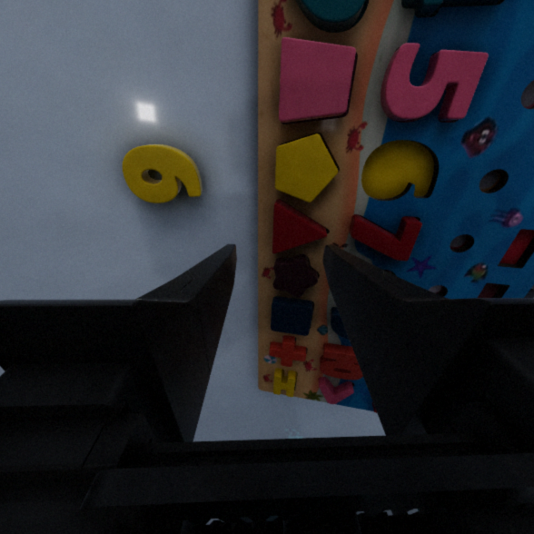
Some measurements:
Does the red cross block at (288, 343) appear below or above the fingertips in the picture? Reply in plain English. In the picture, the red cross block at (288, 343) is below the fingertips.
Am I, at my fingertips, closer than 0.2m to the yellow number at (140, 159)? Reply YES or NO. YES
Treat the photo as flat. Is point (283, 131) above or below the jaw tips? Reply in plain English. In the photo, point (283, 131) is above the jaw tips.
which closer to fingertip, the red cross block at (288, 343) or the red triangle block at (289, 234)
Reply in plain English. Nearer: the red triangle block
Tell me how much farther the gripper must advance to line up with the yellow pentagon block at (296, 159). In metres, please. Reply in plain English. Roughly 0.023m ahead of the tips.
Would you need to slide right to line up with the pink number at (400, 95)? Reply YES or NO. YES
